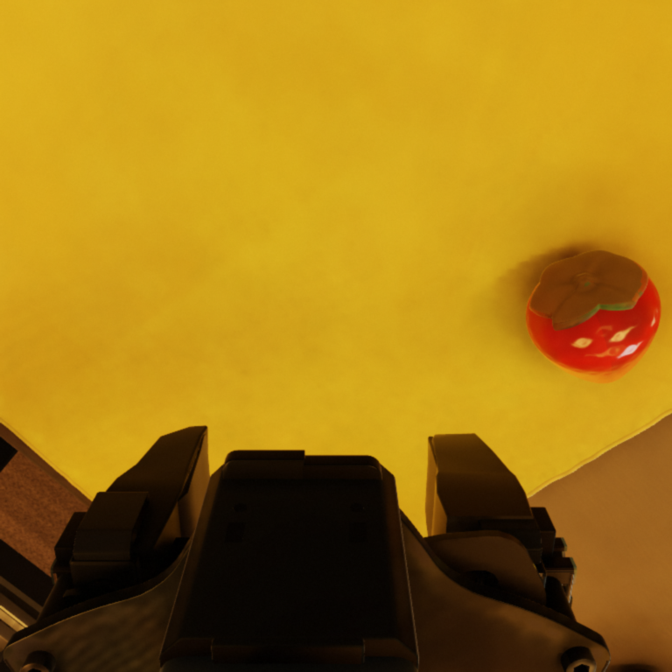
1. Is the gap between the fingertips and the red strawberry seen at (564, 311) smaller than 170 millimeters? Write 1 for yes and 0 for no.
1
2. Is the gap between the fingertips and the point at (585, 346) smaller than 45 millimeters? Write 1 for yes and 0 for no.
0
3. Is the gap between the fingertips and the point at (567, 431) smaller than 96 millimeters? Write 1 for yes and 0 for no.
0
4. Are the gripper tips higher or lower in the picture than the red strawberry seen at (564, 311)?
lower
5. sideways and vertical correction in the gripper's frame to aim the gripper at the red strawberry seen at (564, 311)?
right by 76 millimeters and up by 18 millimeters
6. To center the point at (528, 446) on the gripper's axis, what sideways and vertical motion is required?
right by 81 millimeters and down by 53 millimeters
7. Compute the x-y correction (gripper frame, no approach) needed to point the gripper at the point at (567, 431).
right by 95 millimeters and down by 45 millimeters
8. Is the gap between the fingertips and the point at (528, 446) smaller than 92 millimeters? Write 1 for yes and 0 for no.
0
